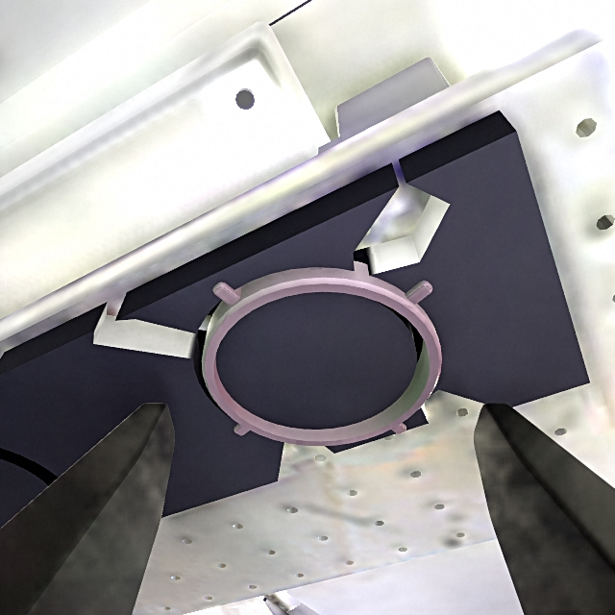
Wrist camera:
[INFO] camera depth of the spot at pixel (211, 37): 4.6 inches.
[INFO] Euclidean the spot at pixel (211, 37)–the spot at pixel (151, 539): 4.0 inches.
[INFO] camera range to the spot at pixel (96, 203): 4.3 inches.
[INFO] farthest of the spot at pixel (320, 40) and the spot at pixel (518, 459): The spot at pixel (320, 40).
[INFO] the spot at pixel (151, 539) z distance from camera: 3.3 inches.
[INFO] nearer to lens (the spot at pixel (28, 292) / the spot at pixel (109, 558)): The spot at pixel (109, 558).
